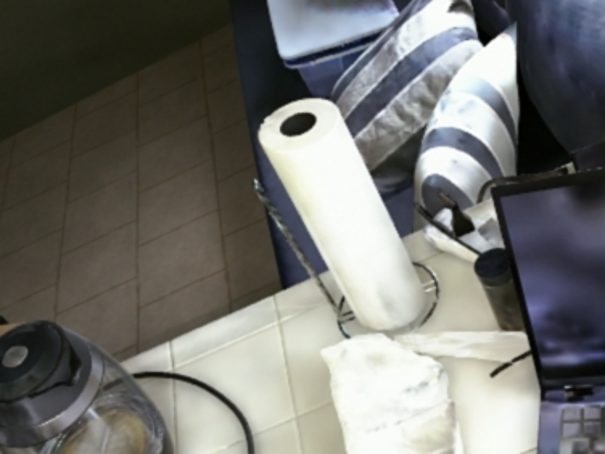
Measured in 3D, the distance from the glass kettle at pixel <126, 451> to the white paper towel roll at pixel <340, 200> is 0.34m.
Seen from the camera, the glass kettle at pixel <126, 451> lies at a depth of 0.96m.
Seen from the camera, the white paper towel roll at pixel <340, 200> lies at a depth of 0.93m.
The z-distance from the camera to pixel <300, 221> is 2.12m.
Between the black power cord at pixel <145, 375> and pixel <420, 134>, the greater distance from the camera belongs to pixel <420, 134>.
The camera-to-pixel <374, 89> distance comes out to 2.03m.
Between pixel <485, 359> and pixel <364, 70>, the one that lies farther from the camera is pixel <364, 70>.
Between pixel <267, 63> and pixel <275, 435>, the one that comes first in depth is pixel <275, 435>.
